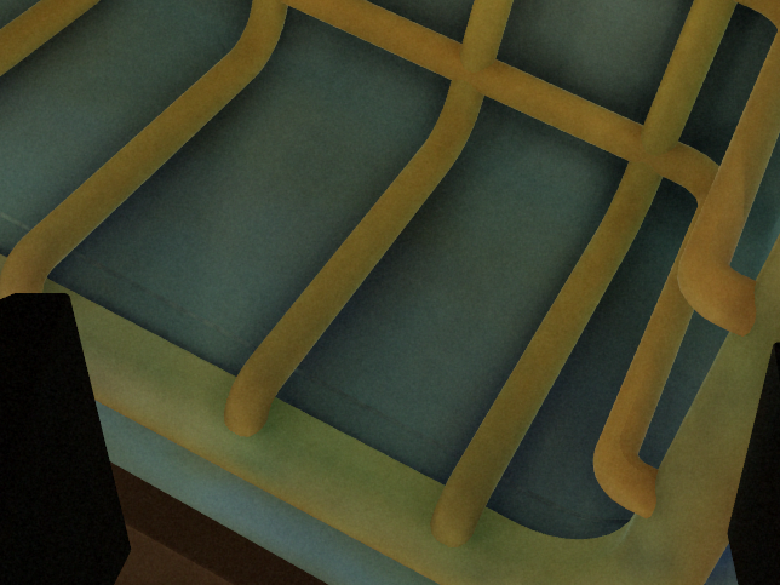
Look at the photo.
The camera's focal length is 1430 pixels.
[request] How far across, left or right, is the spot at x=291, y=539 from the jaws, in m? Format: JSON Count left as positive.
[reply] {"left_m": 0.016}
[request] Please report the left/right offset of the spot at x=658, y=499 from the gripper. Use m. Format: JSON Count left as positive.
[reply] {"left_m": -0.021}
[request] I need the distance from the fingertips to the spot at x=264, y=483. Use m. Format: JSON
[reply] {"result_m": 0.051}
